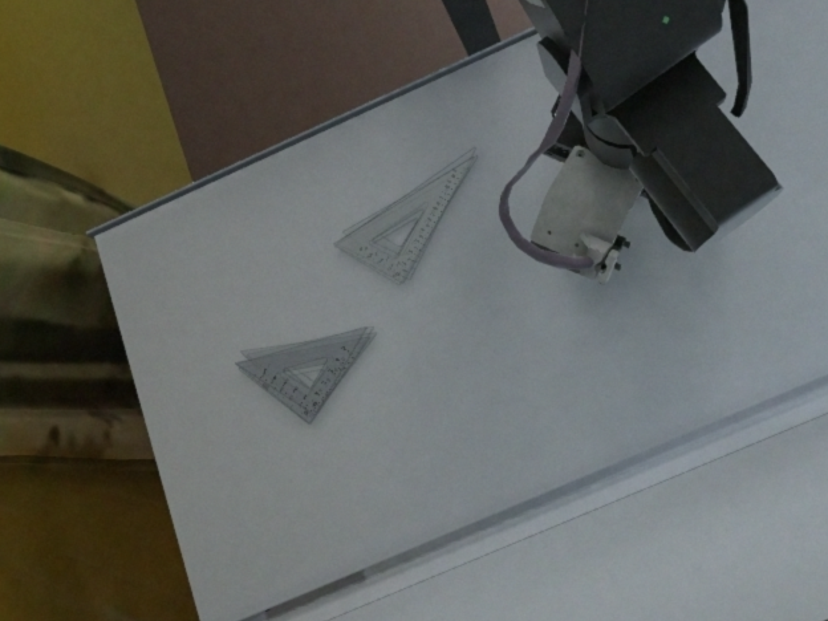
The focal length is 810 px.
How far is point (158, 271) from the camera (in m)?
0.681
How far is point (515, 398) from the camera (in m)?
0.610
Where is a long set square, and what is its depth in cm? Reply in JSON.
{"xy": [431, 214], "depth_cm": 64.4}
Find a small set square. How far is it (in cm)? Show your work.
Position in the image: (341, 343)
Edges: (301, 345), (319, 408)
Size in the image = sqrt((319 - 301)^2 + (408 - 345)^2) = 66 px
True size ≈ 5.2 cm
Distance from the camera = focal length * true size / size in the image = 810 * 5.2 / 66 = 63.8 cm
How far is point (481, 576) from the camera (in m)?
0.372
